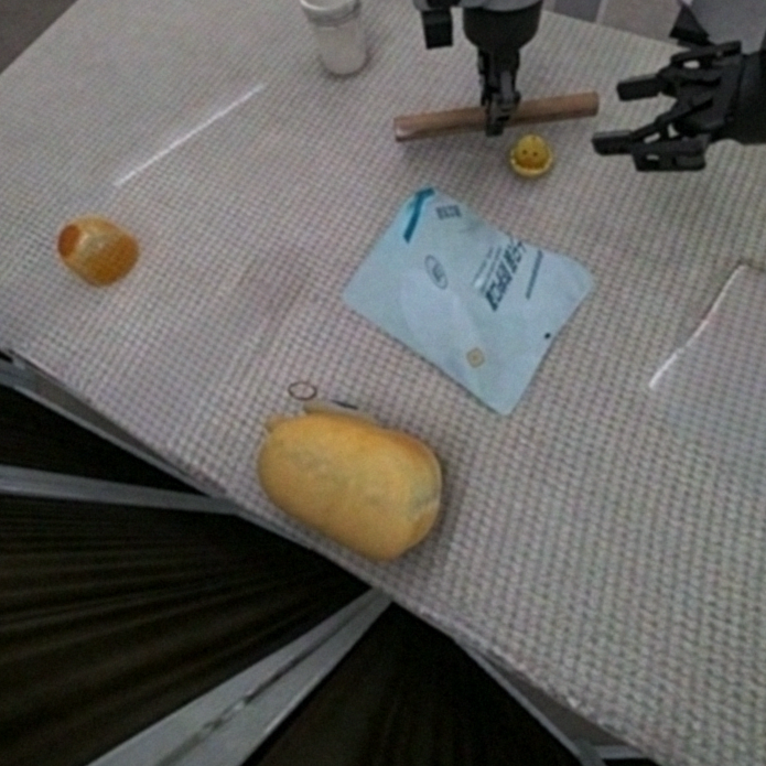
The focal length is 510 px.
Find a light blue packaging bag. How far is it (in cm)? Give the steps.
Pixel: (470, 298)
Endpoints: (386, 230), (549, 345)
Span in the image = √((549 - 386)² + (345 - 230)²) = 199 px
Actual span ≈ 22.7 cm
Depth = focal length · actual span / span in the image = 510 · 22.7 / 199 = 58.2 cm
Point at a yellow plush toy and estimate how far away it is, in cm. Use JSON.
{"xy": [358, 482], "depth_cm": 39.4}
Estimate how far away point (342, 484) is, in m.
0.40
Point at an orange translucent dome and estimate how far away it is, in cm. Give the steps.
Pixel: (81, 244)
Endpoints: (73, 273), (119, 227)
Span in the image = √((119 - 73)² + (273 - 227)²) = 65 px
Actual span ≈ 7.2 cm
Depth = focal length · actual span / span in the image = 510 · 7.2 / 65 = 56.5 cm
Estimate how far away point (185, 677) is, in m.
0.31
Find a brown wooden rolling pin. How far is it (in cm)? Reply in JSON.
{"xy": [416, 123], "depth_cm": 59.8}
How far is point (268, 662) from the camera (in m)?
0.36
